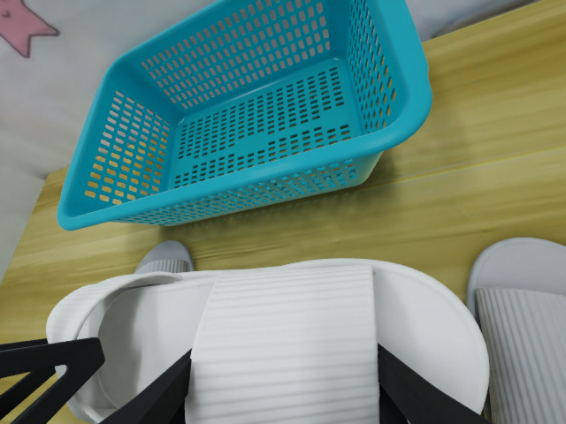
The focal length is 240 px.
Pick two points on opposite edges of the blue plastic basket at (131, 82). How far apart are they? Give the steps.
Real span ≈ 24.1 cm
Opposite edges: (212, 3), (256, 207)
Span in pixels = √((256 - 212)² + (207 - 3)²) = 209 px
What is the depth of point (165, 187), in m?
0.343
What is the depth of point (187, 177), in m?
0.338
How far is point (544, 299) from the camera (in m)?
0.140
